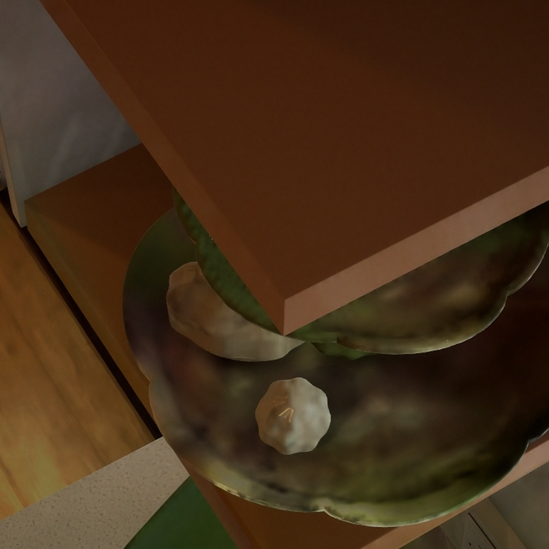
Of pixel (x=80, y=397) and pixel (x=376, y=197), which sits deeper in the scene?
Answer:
pixel (x=80, y=397)
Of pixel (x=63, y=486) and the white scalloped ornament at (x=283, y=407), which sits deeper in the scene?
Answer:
pixel (x=63, y=486)
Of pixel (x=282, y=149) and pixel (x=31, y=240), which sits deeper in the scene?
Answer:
pixel (x=31, y=240)
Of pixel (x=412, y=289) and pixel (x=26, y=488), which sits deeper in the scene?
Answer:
pixel (x=26, y=488)
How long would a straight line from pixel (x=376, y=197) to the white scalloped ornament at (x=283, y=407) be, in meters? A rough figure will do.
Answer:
about 0.2 meters
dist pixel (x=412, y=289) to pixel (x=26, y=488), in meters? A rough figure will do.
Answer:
about 1.9 meters
